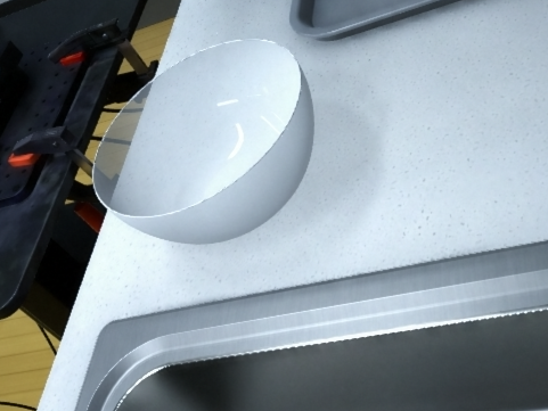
- Pick the nearer of the translucent bowl at (198, 145) and the point at (361, 239).
- the point at (361, 239)
- Say whether the point at (329, 29) sits closer to the lens than the point at (125, 381) does.
- no
- Is the point at (10, 96) farther from the camera than the point at (243, 409)?
- yes
- What distance separates the point at (0, 52) from the camera? Report lengths in cm.
- approx. 104.3 cm
- What distance is the point at (256, 8) from the camera at? Report lengths in cm.
- approx. 90.5 cm
- Distance between the point at (256, 8) and the translucent bowl at (198, 145) please
Report lengths in cm.
- approx. 23.4 cm
